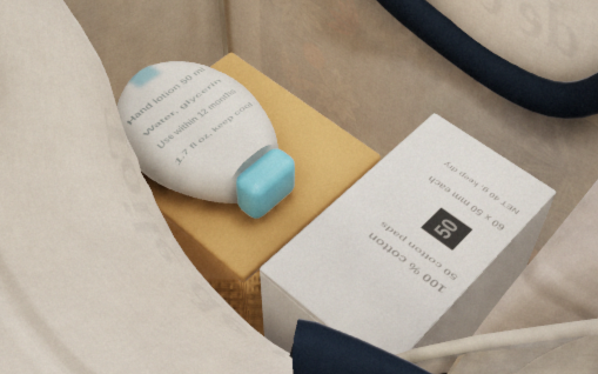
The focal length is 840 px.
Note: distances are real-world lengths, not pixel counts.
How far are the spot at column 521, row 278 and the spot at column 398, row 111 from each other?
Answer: About 8.8 in.
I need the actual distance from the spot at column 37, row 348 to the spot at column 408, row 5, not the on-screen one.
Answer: Roughly 8.8 in.
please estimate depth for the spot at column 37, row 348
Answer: Roughly 7.3 in from the viewpoint.
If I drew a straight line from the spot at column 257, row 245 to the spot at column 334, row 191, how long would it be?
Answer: Best guess: 1.5 in.
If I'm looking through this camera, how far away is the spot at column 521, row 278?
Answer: Approximately 7.4 in.
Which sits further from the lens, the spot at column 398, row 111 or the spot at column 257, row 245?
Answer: It's the spot at column 398, row 111.
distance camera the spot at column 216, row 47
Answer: The depth is 19.0 in.
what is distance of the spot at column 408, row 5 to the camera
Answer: The camera is 13.8 in from the spot at column 408, row 5.
